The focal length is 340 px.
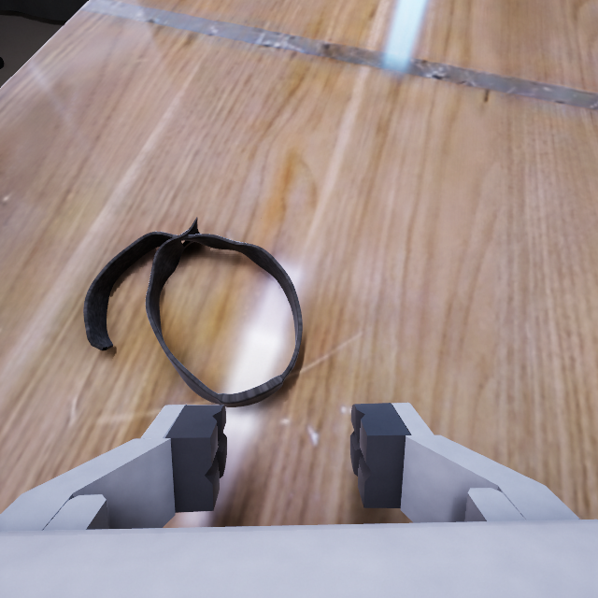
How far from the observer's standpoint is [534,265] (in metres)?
0.167

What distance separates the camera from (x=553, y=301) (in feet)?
0.521

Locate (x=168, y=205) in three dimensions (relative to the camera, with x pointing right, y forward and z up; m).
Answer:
(-0.068, 0.176, 0.049)

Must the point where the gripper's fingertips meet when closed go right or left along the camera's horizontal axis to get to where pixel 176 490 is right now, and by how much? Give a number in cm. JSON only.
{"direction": "left", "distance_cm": 2.4}

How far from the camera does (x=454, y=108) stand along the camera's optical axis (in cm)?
21.5

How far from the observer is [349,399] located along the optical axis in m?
0.137

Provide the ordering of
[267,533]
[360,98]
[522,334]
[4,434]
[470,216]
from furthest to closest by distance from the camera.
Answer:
1. [360,98]
2. [470,216]
3. [522,334]
4. [4,434]
5. [267,533]

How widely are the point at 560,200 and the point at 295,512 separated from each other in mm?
206

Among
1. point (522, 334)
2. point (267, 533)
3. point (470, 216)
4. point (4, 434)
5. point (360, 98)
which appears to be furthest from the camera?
point (360, 98)

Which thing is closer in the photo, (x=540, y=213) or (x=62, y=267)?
(x=62, y=267)

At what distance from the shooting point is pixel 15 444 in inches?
5.00

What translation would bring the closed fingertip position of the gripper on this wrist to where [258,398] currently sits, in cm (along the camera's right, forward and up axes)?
(-1.3, 3.7, -0.4)

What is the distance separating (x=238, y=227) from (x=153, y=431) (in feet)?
0.390

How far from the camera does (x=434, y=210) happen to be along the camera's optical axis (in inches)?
7.08

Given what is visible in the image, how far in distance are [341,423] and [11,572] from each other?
0.371ft

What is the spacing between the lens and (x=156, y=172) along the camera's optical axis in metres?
0.186

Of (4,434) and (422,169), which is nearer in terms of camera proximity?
(4,434)

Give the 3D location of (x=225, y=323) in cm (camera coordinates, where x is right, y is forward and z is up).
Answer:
(-3.3, 15.0, -1.1)

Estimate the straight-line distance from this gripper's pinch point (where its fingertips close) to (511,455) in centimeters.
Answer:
9.7

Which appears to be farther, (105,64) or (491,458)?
(105,64)

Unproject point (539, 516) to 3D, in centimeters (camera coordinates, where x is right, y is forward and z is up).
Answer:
(3.5, 4.9, -3.2)

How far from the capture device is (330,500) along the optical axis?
122mm

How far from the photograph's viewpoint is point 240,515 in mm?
119

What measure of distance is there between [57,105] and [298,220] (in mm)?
170

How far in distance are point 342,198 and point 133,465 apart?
15.6 cm

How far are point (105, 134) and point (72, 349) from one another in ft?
0.431

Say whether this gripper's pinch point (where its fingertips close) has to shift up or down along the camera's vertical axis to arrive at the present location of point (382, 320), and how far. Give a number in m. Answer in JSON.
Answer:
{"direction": "up", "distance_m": 0.025}
